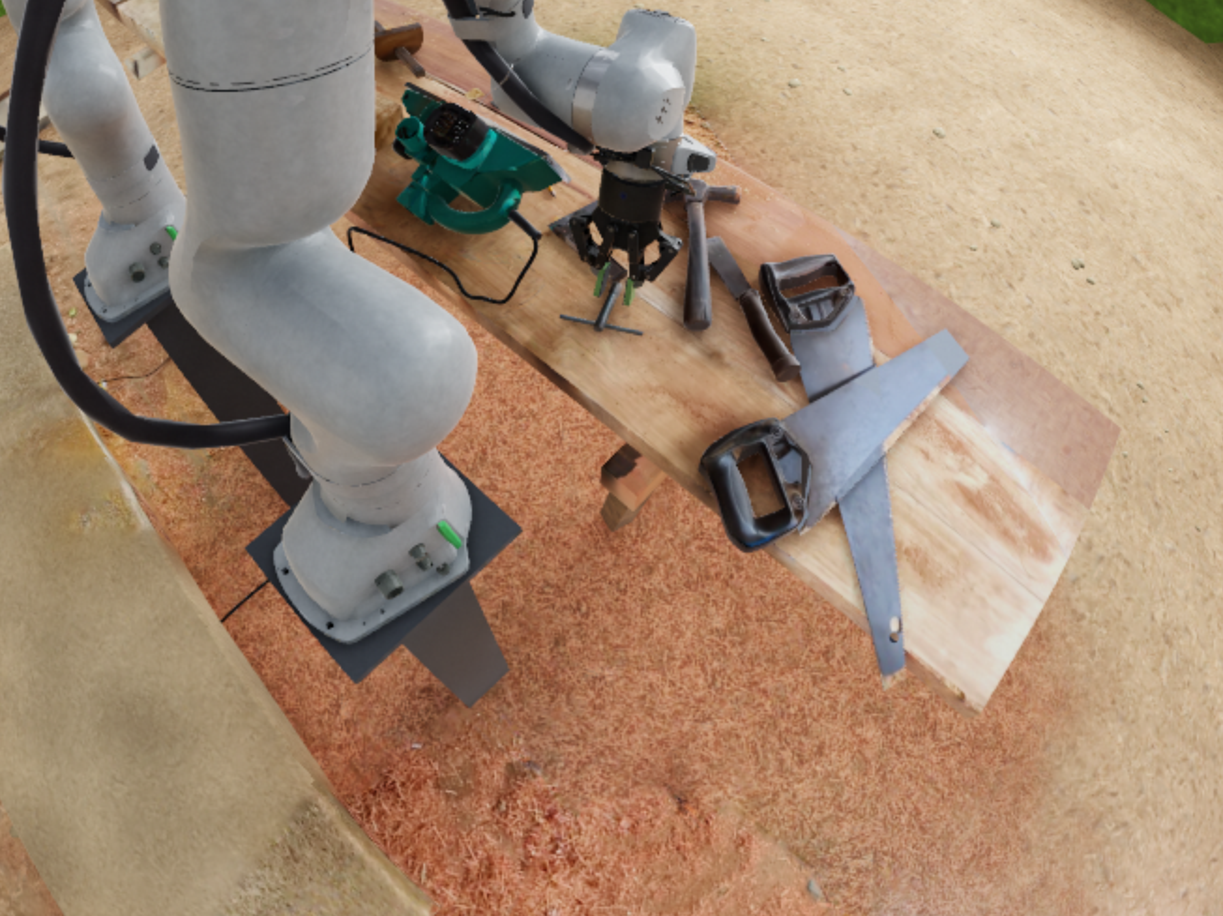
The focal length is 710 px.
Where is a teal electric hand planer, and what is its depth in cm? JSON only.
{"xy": [463, 139], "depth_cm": 84.7}
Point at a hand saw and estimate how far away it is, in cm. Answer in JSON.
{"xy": [834, 461], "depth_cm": 76.1}
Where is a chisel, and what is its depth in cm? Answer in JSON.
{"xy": [718, 250], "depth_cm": 94.5}
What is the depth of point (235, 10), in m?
0.25
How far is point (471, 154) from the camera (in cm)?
87.5
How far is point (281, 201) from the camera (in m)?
0.33
